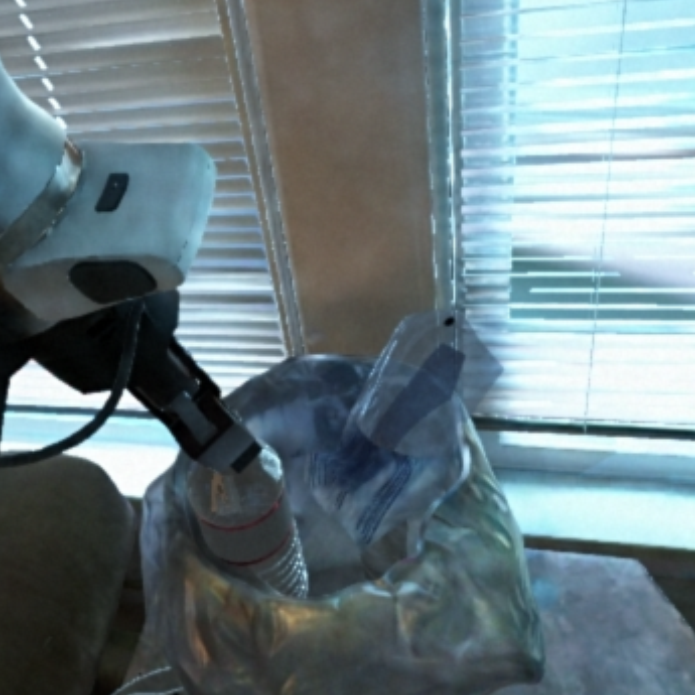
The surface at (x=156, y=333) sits 307 mm from the camera.
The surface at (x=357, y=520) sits 464 mm from the camera.
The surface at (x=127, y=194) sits 243 mm from the camera.
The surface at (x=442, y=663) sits 440 mm from the camera.
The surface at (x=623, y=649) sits 664 mm from the camera.
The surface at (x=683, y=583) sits 932 mm from the camera.
